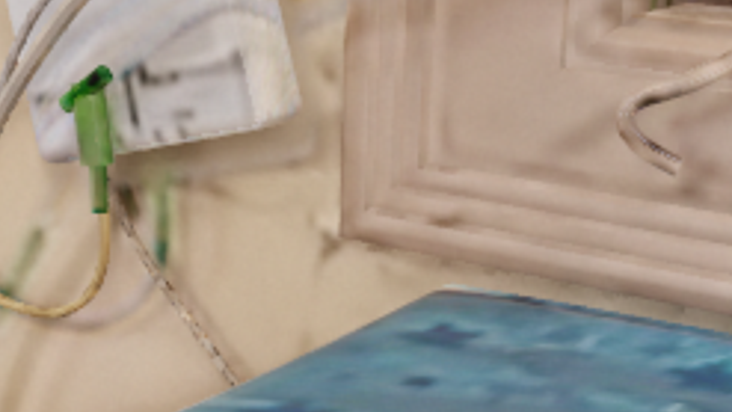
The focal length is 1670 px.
Let me know the depth of the spot at pixel (214, 34). (Unit: centimetres) No need to be exact. -> 46 cm
What is the distance between the camera and the spot at pixel (120, 51) (centimetres)? No need to be exact. -> 48 cm
the spot at pixel (122, 128) further than 100 cm from cam
Reply YES or NO. -> NO
Based on this photo, what's the distance between the spot at pixel (460, 96) and the spot at pixel (309, 179) (centimetres)? No need to be exact. -> 6 cm
please estimate depth for the spot at pixel (647, 241)
(Unit: centimetres) No need to be exact. -> 43 cm
Estimate the camera's range to the spot at pixel (644, 42). (Unit: centimetres) No need to be exact. -> 43 cm
